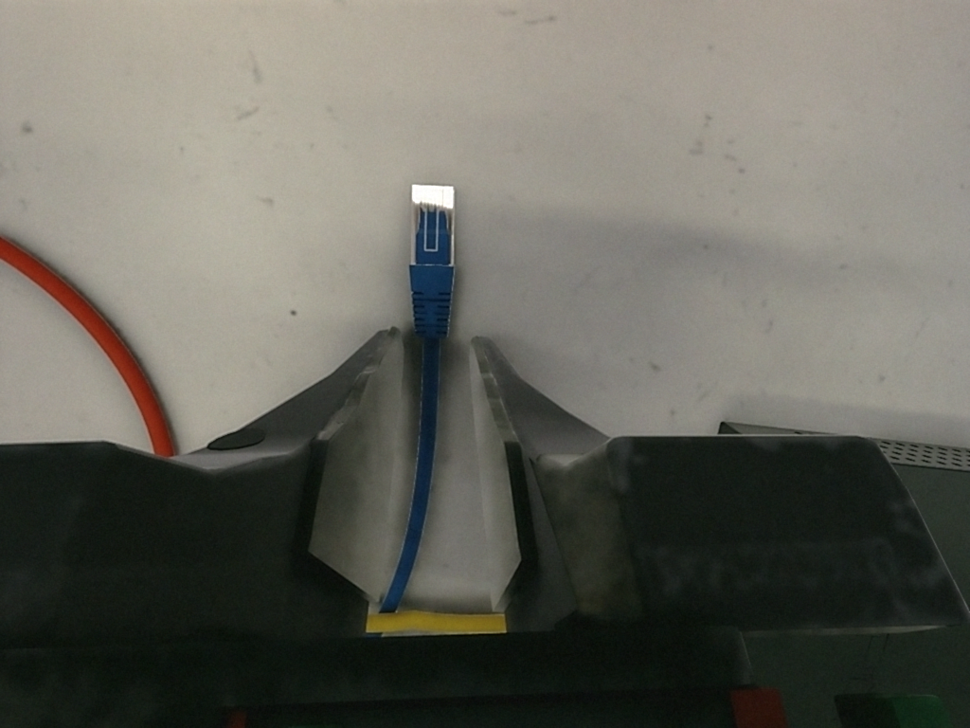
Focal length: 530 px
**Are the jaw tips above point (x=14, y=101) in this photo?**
Nope.

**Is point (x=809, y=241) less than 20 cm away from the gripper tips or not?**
Yep

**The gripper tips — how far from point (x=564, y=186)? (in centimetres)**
Estimated at 5.8 cm.

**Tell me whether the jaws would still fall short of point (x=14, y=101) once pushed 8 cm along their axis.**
Nope

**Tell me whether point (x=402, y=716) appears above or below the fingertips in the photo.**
In the photo, point (x=402, y=716) is below the fingertips.

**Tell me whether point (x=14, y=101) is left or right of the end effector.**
Left for point (x=14, y=101).

